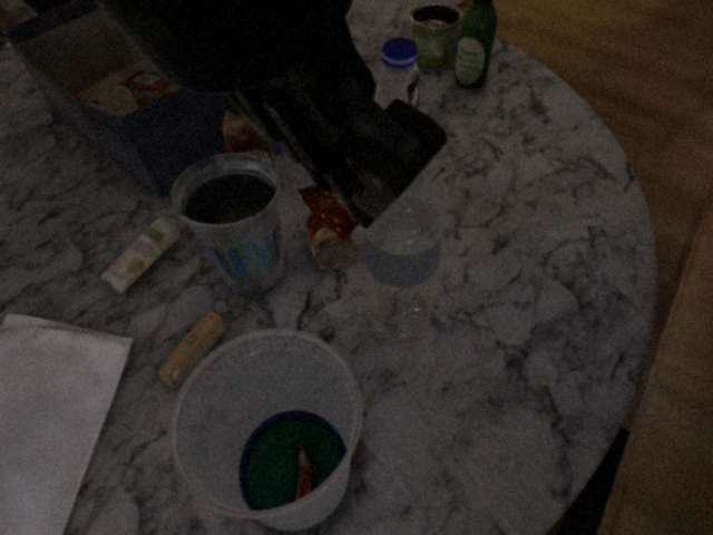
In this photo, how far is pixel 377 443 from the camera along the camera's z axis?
42.2 cm

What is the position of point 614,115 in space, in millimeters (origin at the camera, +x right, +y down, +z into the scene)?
(975, -575, 1872)

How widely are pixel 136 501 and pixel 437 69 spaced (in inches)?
27.09

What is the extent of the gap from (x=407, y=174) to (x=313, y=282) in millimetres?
376

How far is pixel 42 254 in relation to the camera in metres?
0.569

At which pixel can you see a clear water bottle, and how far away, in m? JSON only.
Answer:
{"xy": [410, 285], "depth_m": 0.404}

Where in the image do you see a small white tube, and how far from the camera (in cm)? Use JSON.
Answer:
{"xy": [130, 270], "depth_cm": 52.1}

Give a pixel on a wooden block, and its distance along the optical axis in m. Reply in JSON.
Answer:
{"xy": [192, 352], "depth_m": 0.458}

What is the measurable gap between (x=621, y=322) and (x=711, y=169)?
156.1cm

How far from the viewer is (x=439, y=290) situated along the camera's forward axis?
0.516 metres

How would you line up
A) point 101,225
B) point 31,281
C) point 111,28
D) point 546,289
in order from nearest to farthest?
point 546,289, point 31,281, point 101,225, point 111,28

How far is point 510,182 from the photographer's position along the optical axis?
0.609 meters

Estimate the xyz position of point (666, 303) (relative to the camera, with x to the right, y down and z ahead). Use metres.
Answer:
(0.852, 0.099, 1.359)

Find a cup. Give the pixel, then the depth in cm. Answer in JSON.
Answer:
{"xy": [236, 225], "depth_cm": 42.2}

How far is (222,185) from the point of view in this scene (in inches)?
19.47

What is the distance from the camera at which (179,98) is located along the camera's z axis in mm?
559

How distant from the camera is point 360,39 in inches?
32.84

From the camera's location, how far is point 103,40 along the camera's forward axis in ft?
2.469

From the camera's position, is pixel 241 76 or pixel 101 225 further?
pixel 101 225

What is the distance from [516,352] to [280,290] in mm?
245

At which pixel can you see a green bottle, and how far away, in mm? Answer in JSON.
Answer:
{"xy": [478, 65], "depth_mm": 698}

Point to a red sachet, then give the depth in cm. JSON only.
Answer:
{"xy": [331, 215], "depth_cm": 25.6}
